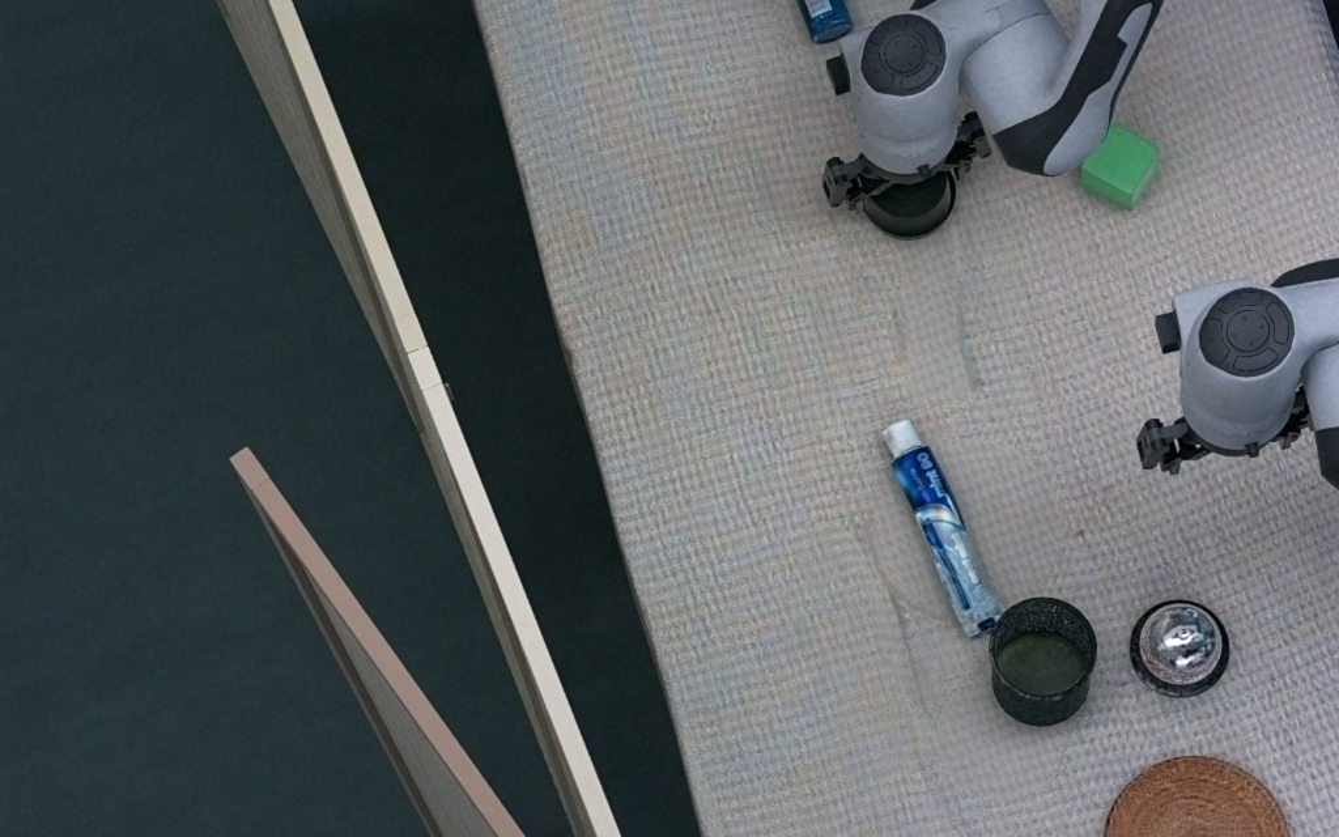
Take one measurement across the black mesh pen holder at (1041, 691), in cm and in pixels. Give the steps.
Actual size ≈ 8.7 cm
Opposite edges: (991, 661), (1095, 661)
Size in pixels = 1095 - 991 = 104 px
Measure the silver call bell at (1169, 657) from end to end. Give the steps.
Actual size ≈ 8.6 cm
Opposite edges: (1144, 683), (1214, 613)
Size in pixels = √((1214 - 1144)² + (683 - 613)²) = 99 px
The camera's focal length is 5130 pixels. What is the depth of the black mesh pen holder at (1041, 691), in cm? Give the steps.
Depth = focal length · actual size / size in pixels = 5130 · 8.7 / 104 = 429.1 cm
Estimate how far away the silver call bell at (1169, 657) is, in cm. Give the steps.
Depth = focal length · actual size / size in pixels = 5130 · 8.6 / 99 = 445.6 cm
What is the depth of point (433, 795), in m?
4.182
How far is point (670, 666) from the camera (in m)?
4.411
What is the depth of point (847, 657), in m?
4.406
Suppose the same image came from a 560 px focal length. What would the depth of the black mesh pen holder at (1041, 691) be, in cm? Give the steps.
Depth = focal length · actual size / size in pixels = 560 · 8.7 / 104 = 46.8 cm
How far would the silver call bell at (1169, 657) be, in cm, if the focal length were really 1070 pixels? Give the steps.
Depth = focal length · actual size / size in pixels = 1070 · 8.6 / 99 = 92.9 cm
